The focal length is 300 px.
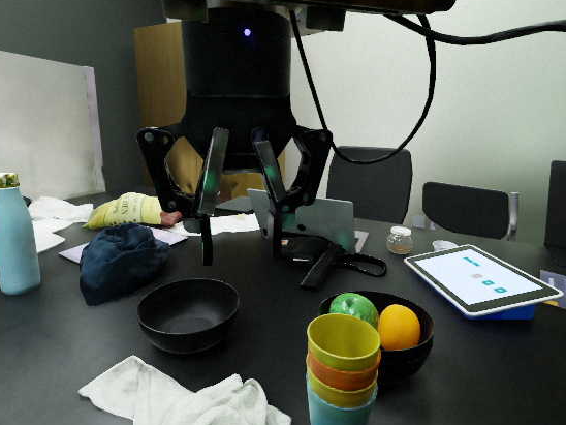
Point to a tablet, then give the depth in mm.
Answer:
[512, 297], 621 mm

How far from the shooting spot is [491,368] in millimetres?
505

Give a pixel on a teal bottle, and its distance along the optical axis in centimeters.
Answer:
(14,265), 61.2 centimeters

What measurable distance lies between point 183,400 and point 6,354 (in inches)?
12.63

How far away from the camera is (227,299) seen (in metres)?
0.589

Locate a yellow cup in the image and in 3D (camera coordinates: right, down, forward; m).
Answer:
(325,338), at (0.051, 0.152, 0.378)

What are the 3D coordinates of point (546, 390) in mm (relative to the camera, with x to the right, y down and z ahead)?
(382, 257, 471)

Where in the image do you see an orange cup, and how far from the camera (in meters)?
(355,384), 0.314 meters

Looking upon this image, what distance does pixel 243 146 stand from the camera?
0.707ft

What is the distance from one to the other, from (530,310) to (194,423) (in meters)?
0.660

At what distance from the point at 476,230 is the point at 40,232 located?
5.611ft

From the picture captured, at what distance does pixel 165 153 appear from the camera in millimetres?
201

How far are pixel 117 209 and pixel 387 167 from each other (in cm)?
137.2

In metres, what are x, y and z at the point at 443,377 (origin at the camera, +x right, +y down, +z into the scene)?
(0.241, 0.248, 0.481)

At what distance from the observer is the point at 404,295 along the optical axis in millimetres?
708

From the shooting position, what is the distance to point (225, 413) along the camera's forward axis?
1.151 ft

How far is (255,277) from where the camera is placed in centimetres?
75.3

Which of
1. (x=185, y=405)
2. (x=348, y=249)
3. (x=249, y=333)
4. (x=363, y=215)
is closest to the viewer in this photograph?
(x=185, y=405)

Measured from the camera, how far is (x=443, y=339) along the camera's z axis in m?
0.567

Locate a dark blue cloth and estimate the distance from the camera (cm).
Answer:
[125,266], 65.8 cm

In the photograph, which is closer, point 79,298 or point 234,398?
point 234,398

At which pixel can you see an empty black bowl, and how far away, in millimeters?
(198,306), 600 millimeters
